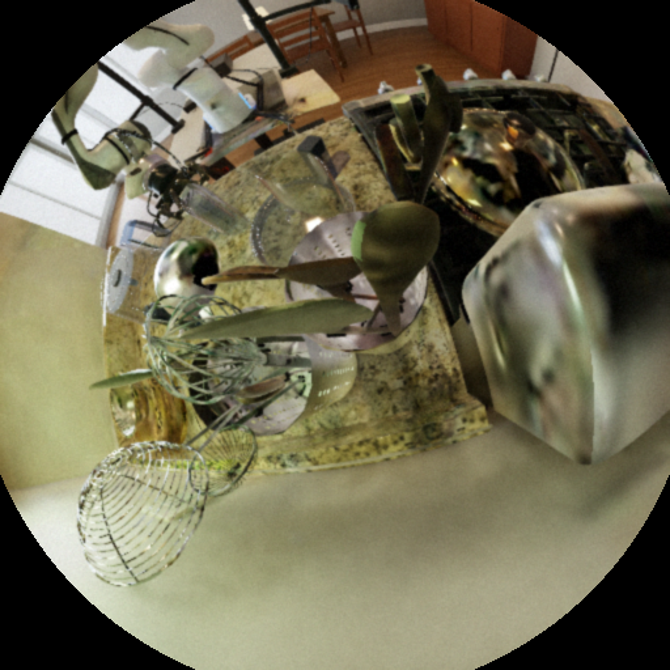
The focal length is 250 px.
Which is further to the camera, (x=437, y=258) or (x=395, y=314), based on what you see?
(x=437, y=258)

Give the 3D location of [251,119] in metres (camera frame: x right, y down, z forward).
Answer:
(-0.260, -0.672, 0.545)

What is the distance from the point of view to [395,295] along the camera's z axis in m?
0.172

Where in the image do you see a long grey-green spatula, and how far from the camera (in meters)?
(255, 316), 0.069 meters

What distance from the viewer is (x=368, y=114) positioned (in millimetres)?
395

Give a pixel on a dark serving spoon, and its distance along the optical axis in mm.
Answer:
(403,244), 117 mm

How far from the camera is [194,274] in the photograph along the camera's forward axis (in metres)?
0.188

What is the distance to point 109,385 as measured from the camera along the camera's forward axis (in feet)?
0.505

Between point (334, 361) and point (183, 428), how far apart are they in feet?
1.376

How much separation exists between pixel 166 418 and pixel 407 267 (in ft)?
1.666

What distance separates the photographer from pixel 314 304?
0.223 feet

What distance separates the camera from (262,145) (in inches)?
59.25

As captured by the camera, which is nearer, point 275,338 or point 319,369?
point 319,369

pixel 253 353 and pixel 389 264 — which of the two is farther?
pixel 253 353

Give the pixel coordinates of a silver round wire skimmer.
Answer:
(174, 558)

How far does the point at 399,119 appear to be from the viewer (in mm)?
88

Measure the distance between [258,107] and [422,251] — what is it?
2.739 feet

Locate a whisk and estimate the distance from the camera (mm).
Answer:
(272, 361), 240 mm

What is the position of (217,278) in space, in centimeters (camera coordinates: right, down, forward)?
(-8.7, -4.2, 16.9)

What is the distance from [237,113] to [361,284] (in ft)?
2.372

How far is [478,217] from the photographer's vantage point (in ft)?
0.793
